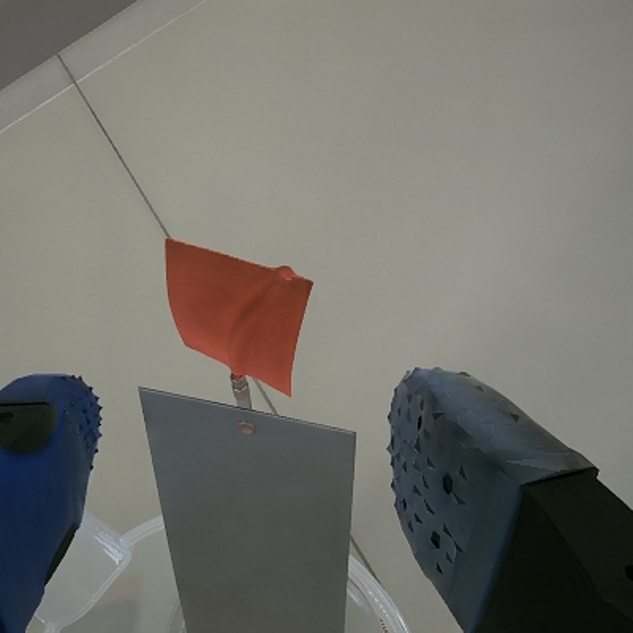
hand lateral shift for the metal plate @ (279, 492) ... Right by 0.007 m.
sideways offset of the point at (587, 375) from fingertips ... Right by 0.113 m.
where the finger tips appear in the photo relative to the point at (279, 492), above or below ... Above.
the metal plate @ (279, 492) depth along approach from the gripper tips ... 0.017 m.
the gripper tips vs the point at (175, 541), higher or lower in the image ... Higher.
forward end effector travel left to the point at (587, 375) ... 0.101 m.
